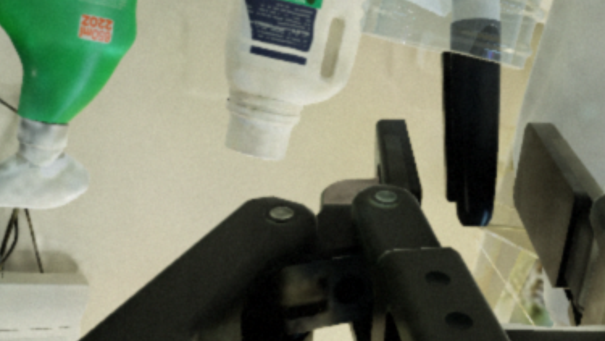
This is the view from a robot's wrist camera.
estimated depth of the marker located at (481, 123) = 16cm.
true distance the marker located at (481, 123) to the spot at (121, 248) = 82cm.
range offset the spot at (341, 81) behind the spot at (363, 269) = 57cm.
the spot at (600, 120) depth from viewpoint = 32cm.
3D dist the spot at (375, 197) to the spot at (202, 122) = 82cm.
the spot at (507, 188) distance to camera = 121cm.
straight-line distance the spot at (341, 81) to the spot at (507, 188) = 62cm.
the spot at (375, 197) depth value = 12cm.
